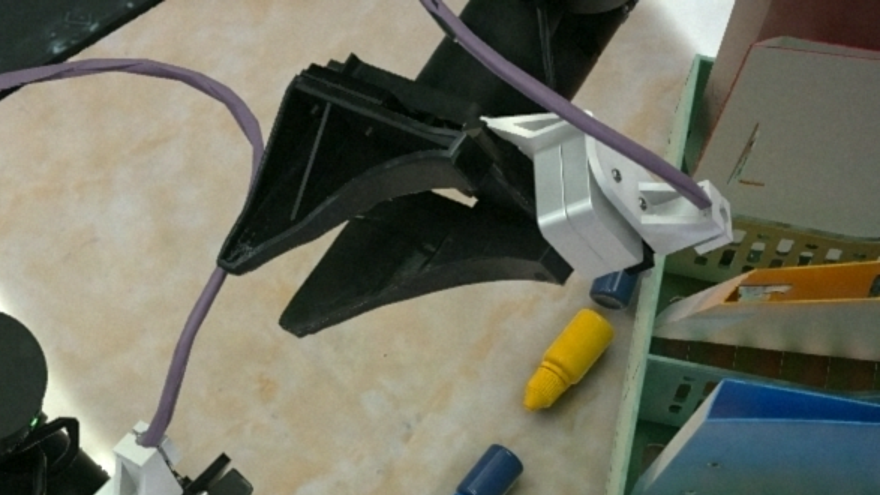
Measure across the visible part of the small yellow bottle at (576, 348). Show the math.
Real size: about 3.4 cm
Opposite edges: (560, 368), (602, 317)
Apparent size = sqrt((602 - 560)^2 + (368 - 317)^2) = 66 px
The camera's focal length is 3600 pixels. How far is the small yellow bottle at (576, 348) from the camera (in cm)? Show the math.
Distance from the camera = focal length * real size / apparent size = 3600 * 3.4 / 66 = 185.5 cm
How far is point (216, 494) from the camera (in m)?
1.52
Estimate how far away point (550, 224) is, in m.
1.34
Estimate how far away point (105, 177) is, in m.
1.85
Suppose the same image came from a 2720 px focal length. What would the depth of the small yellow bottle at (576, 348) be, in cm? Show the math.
Distance from the camera = focal length * real size / apparent size = 2720 * 3.4 / 66 = 140.1 cm
